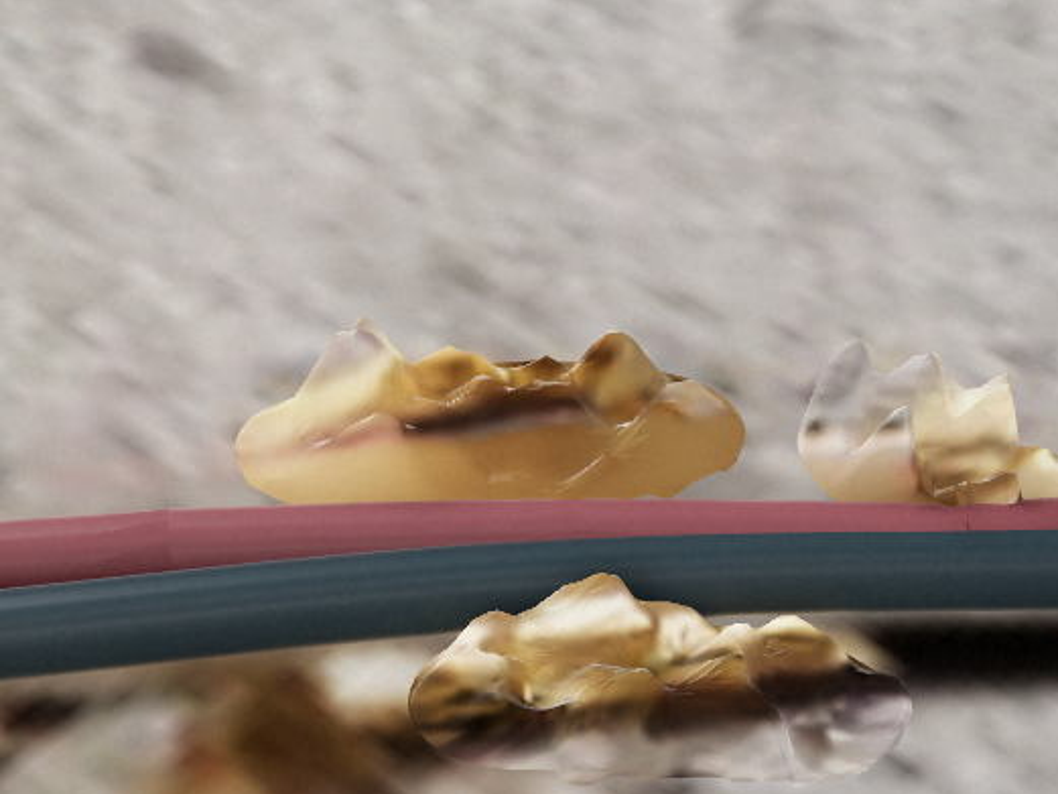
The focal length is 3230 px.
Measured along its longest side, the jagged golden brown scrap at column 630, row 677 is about 7.2 centimeters.
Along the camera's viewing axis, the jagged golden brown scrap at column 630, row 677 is 49.9 centimeters out.
